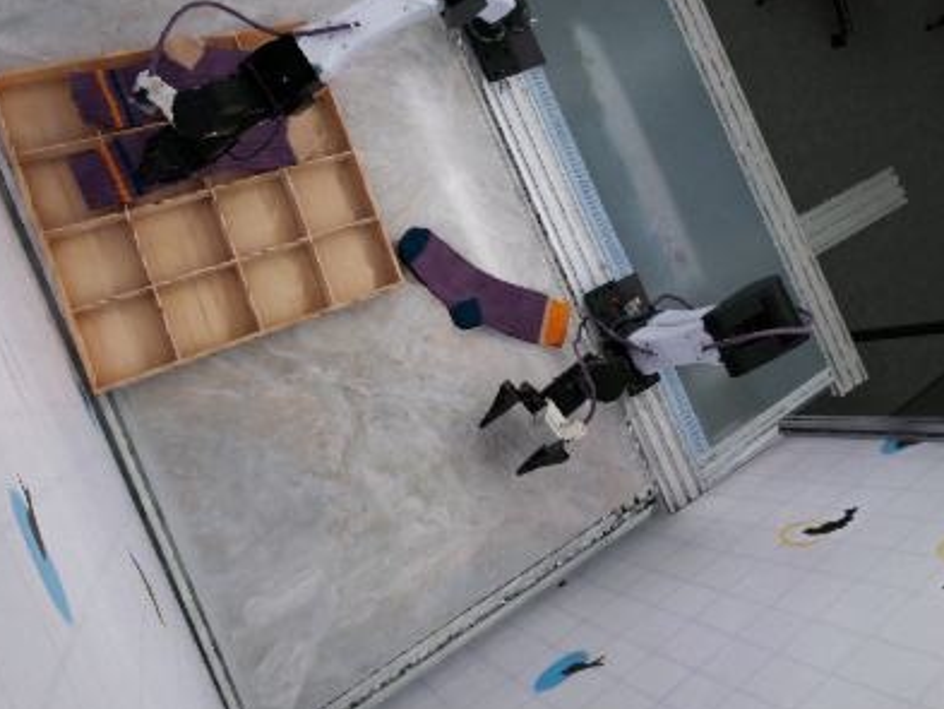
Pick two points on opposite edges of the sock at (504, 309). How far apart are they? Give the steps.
Real size ≈ 30.8 cm
Endpoints: (404, 257), (564, 340)
Size in pixels = √((564 - 404)² + (340 - 257)²) = 180 px
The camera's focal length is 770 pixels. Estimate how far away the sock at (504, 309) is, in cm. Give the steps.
Depth = focal length · real size / size in pixels = 770 · 30.8 / 180 = 131.8 cm
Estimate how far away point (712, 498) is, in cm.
134.1
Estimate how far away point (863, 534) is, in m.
1.024
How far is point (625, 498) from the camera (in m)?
1.317
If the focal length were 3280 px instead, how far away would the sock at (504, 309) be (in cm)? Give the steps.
Depth = focal length · real size / size in pixels = 3280 · 30.8 / 180 = 561.2 cm
